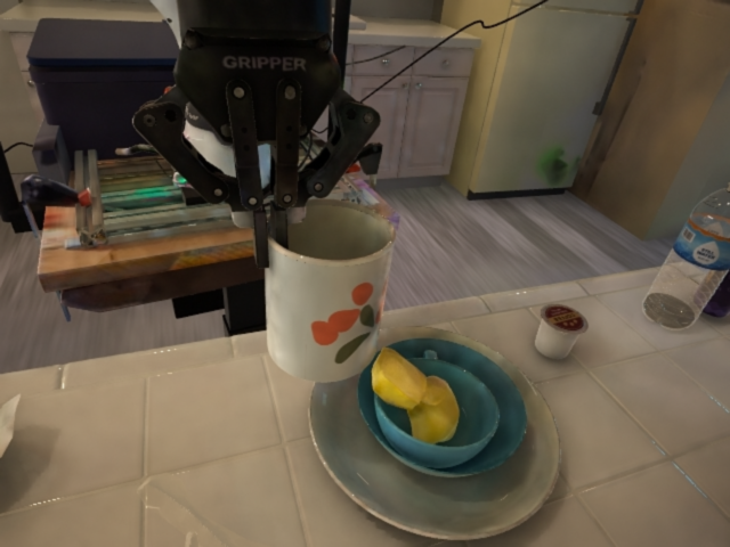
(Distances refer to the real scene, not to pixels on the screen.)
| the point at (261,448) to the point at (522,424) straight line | 22 cm |
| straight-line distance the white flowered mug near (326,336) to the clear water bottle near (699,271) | 47 cm |
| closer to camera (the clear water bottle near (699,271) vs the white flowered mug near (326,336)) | the white flowered mug |
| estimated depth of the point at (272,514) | 36 cm |
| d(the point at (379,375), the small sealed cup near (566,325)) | 24 cm |
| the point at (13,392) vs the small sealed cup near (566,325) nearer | the point at (13,392) |
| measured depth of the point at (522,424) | 39 cm |
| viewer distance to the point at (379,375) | 37 cm |
